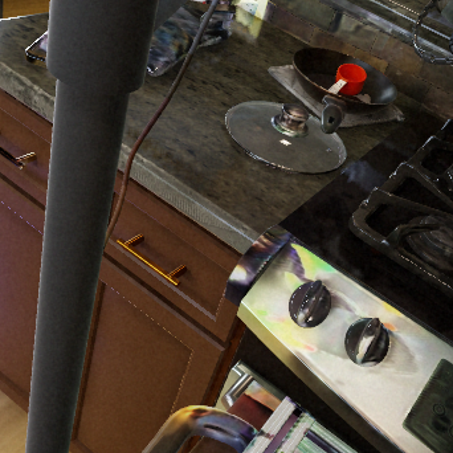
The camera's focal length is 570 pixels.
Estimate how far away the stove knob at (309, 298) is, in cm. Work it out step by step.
Actual span ≈ 5.2 cm
Opposite edges: (309, 282), (309, 328)
Apparent span = 328 - 282 = 46 px
Distance from the camera = focal length * actual span / apparent span = 570 * 5.2 / 46 = 64.4 cm
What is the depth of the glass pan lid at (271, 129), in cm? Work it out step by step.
Actual span ≈ 19.2 cm
Opposite edges: (229, 108), (342, 165)
Apparent span = sqrt((342 - 229)^2 + (165 - 108)^2) = 127 px
Distance from the camera = focal length * actual span / apparent span = 570 * 19.2 / 127 = 86.2 cm
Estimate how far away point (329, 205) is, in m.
0.768
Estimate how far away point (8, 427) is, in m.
1.325
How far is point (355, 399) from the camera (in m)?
0.598
